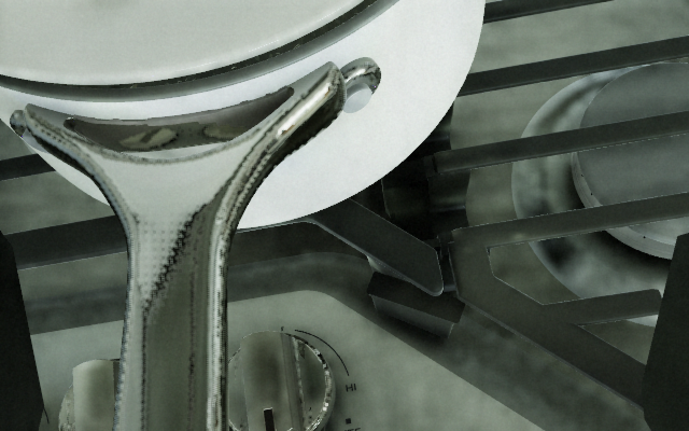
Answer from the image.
Input: What's the distance between the stove grate @ (560, 338) and the white saucepan @ (211, 188)?
a) 5.7 inches b) 10.6 inches c) 36.7 inches d) 19.7 inches
Output: a
Input: Quick one: the stove grate @ (560, 338) nearer the lens than the white saucepan @ (211, 188)?
a) Yes b) No
Output: b
Input: I'd like to know which is nearer the camera: the spot at (446, 164) or the spot at (134, 350).
a) the spot at (134, 350) b) the spot at (446, 164)
Output: a
Input: Tell me by how much the spot at (492, 258) is farther from the camera than the spot at (51, 89).
a) 2.9 inches b) 6.0 inches
Output: b
Input: does the spot at (665, 110) sit further than 6 inches away from the lens
a) No b) Yes
Output: b
Input: How far into the scene is the spot at (57, 301), counting from the camera?
a) 13.8 inches b) 3.3 inches c) 1.6 inches d) 6.8 inches
Output: a
